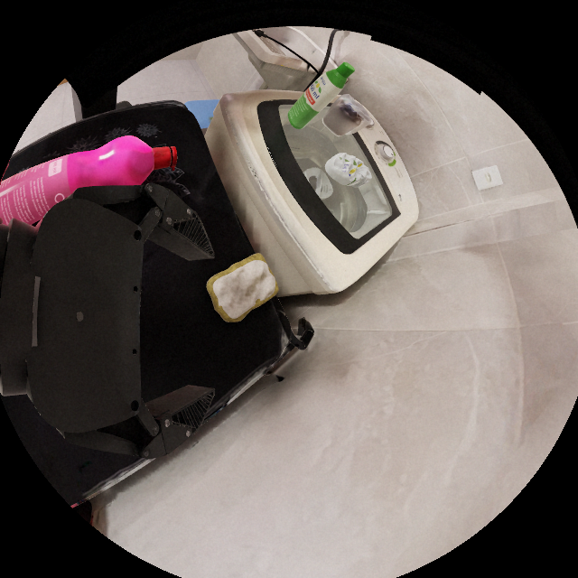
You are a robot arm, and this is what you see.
Which has the larger distance to the camera, the crumpled white bag at column 347, row 171 or the yellow sponge at column 235, row 285? Answer in a sentence.
Answer: That's the crumpled white bag.
Would you mind estimating how wide the yellow sponge at column 235, row 285 is? Tell me briefly.
Answer: 2.4 inches wide.
The translucent whitish bag at column 345, row 112 is how far from the camera? Tell me briefly.
Answer: Roughly 16.0 inches from the viewpoint.
